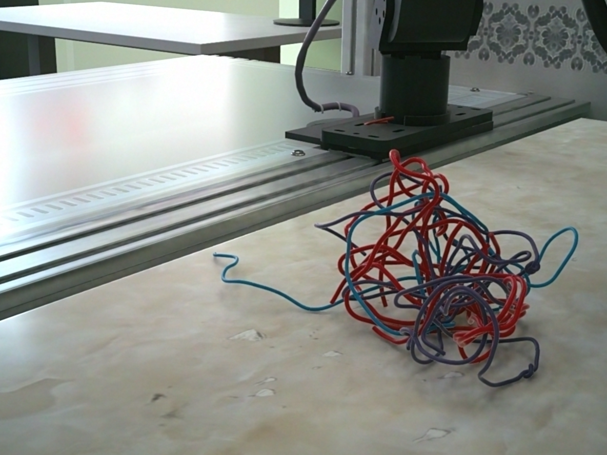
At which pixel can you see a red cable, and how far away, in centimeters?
[477, 233], 44.2 centimeters

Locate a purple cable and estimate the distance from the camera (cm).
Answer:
(478,297), 37.2 cm

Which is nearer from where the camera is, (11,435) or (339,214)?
(11,435)

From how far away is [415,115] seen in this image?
82.8cm

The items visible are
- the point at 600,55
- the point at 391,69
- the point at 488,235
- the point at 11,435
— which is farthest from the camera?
the point at 600,55

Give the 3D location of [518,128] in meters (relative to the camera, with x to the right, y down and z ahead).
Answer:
(0.216, -0.099, 0.937)

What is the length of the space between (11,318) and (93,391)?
3.58 inches

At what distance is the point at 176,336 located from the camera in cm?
43.4

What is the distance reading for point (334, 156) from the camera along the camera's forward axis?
793 mm

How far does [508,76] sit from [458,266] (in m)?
0.739

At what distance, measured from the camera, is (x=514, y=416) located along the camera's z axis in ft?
1.205

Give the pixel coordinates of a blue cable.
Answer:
(352, 227)

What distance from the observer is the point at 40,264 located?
0.526 metres

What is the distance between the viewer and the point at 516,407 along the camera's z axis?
374 millimetres

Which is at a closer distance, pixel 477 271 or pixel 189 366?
pixel 189 366

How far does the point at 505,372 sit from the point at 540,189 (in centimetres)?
31.9

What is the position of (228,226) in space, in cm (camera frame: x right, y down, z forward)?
(-5.0, -0.1, 61.6)

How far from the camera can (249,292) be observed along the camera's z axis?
1.603ft

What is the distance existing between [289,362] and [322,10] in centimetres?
46.8

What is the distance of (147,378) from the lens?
0.393m
